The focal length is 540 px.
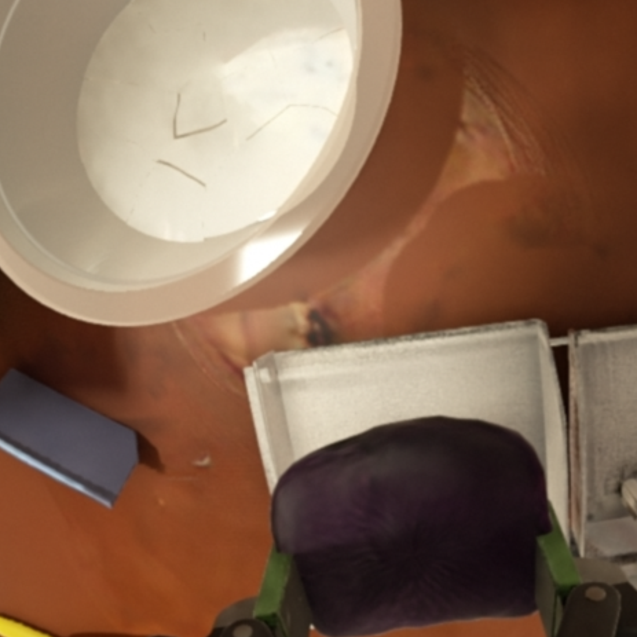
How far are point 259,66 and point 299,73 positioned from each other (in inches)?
0.56

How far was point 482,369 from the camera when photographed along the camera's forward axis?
195 millimetres

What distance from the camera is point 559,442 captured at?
0.571 feet

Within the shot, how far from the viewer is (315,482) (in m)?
0.134

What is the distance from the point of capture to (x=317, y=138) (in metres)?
0.170

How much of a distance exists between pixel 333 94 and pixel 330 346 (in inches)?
3.59

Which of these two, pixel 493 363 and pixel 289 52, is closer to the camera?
pixel 289 52

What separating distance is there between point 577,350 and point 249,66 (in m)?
0.147

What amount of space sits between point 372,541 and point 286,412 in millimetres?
84

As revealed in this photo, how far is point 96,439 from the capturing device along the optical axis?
0.234 metres

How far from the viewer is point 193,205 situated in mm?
180

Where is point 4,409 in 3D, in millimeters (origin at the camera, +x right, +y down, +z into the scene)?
(-152, 39, 231)

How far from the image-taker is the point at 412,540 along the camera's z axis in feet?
0.440

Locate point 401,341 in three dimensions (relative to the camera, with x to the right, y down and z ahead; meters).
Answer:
(0.030, 0.009, 0.199)

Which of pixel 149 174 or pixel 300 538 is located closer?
pixel 300 538

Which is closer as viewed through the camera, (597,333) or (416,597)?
(416,597)

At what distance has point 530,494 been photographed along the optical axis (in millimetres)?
119
